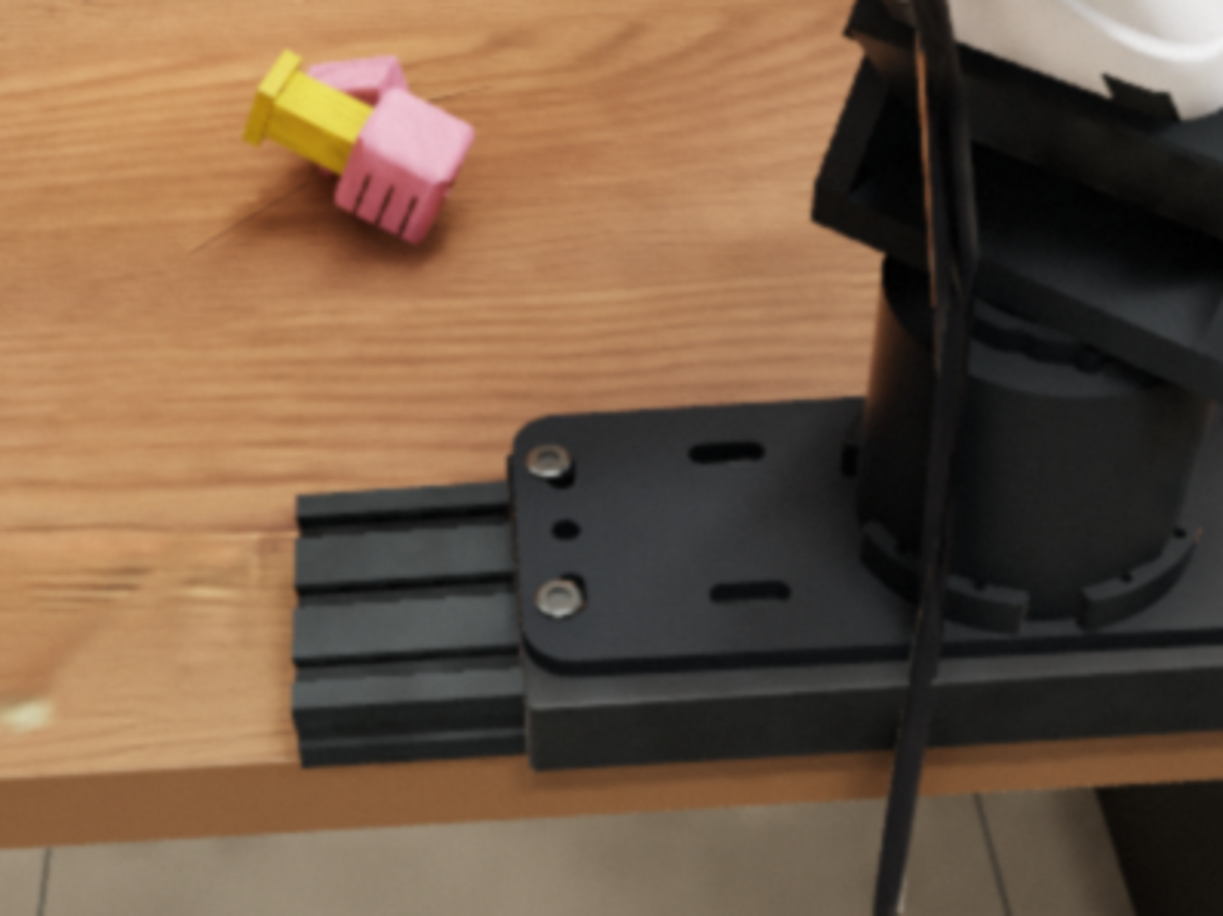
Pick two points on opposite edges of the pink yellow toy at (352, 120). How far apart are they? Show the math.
True size ≈ 5.6 cm
Edge pixels: (273, 66), (451, 189)
Apparent size = √((451 - 273)² + (189 - 66)²) = 216 px
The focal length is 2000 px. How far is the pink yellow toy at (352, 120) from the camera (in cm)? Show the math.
Depth = focal length · true size / apparent size = 2000 · 5.6 / 216 = 51.9 cm
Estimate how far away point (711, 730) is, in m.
0.392
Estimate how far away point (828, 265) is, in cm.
50.3
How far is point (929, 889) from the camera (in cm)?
123.3
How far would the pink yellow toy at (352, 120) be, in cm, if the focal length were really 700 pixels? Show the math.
Depth = focal length · true size / apparent size = 700 · 5.6 / 216 = 18.1 cm
